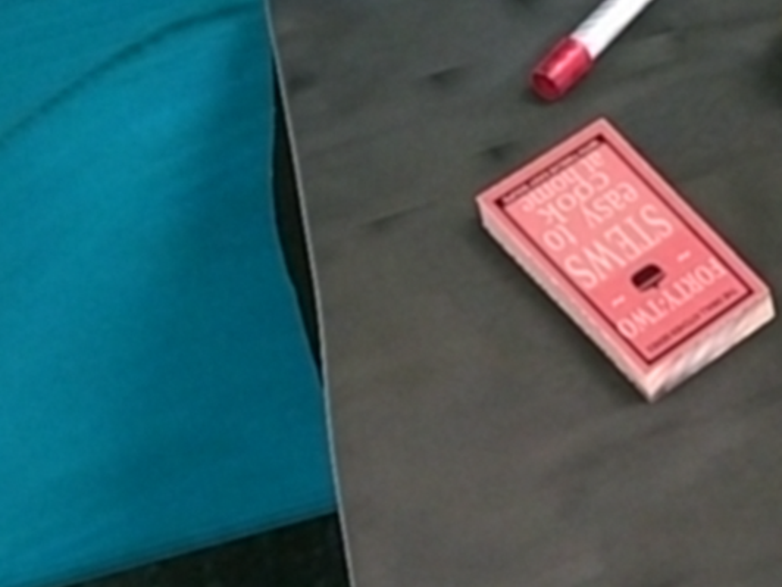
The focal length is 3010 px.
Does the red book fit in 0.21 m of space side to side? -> yes
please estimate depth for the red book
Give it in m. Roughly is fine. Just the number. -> 1.5
